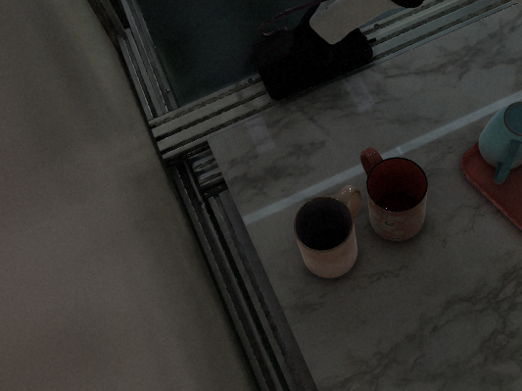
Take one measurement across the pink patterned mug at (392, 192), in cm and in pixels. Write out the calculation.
Actual span ≈ 8.7 cm
Endpoints: (367, 196), (427, 187)
Span in pixels = √((427 − 367)² + (196 − 187)²) = 61 px
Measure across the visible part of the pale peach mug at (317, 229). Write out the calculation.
Actual span ≈ 8.8 cm
Endpoints: (293, 228), (355, 233)
Span in pixels = √((355 − 293)² + (233 − 228)²) = 62 px
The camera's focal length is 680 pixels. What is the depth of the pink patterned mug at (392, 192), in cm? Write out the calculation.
Distance from the camera = focal length × actual span / span in pixels = 680 × 8.7 / 61 = 97.0 cm
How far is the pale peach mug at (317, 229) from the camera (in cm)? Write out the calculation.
Distance from the camera = focal length × actual span / span in pixels = 680 × 8.8 / 62 = 96.5 cm
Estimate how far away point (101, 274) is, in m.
0.449
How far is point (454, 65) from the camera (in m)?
1.199
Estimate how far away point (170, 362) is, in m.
0.539
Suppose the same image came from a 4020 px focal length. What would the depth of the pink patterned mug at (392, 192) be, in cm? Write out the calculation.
Distance from the camera = focal length × actual span / span in pixels = 4020 × 8.7 / 61 = 573.3 cm
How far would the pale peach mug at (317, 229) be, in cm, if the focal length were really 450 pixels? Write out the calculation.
Distance from the camera = focal length × actual span / span in pixels = 450 × 8.8 / 62 = 63.9 cm
